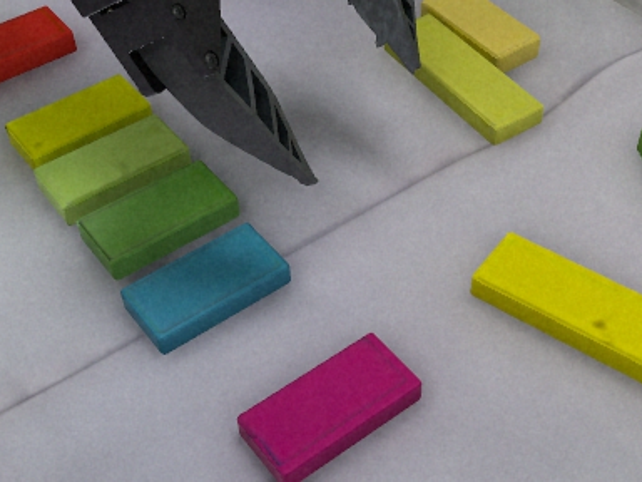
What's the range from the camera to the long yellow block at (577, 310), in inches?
14.5 in.

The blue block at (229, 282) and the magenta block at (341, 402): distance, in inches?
2.8 in.

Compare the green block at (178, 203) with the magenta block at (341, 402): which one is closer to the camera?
The magenta block.

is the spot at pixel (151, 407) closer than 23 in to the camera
Yep.

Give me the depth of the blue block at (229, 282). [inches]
15.2 in.

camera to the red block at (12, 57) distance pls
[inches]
19.3 in.

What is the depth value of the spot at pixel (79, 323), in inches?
15.3 in.

